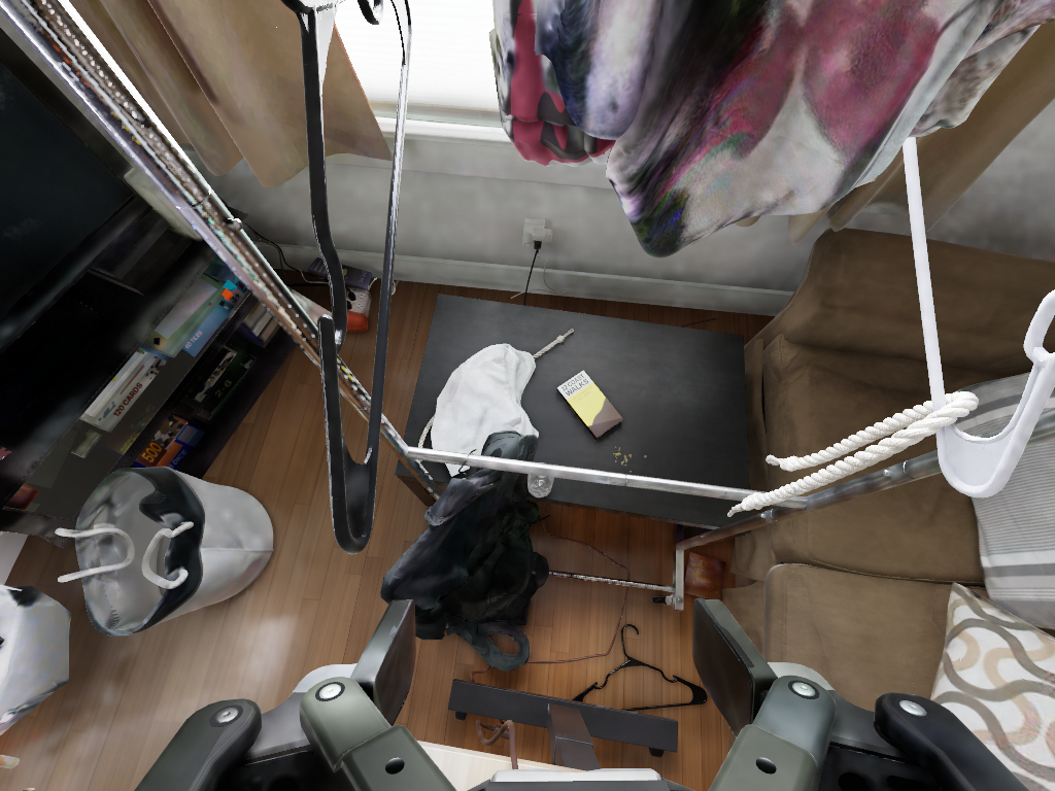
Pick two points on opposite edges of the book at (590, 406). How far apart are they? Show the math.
True size ~ 17.5 cm
Edges: (569, 379), (609, 429)
Size in pixels = sqrt((609 - 569)**2 + (429 - 379)**2) = 64 px
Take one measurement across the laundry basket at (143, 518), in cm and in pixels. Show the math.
True size ~ 41.1 cm
Edges: (133, 467), (187, 612)
Size in pixels = sqrt((187 - 133)**2 + (612 - 467)**2) = 155 px
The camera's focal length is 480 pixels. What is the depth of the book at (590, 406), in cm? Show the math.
Distance from the camera = focal length * true size / size in pixels = 480 * 17.5 / 64 = 131.2 cm
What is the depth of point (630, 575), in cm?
156.7
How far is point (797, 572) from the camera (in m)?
1.17
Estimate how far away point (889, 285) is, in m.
1.16
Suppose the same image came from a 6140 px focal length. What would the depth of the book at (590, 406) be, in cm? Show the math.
Distance from the camera = focal length * true size / size in pixels = 6140 * 17.5 / 64 = 1678.9 cm
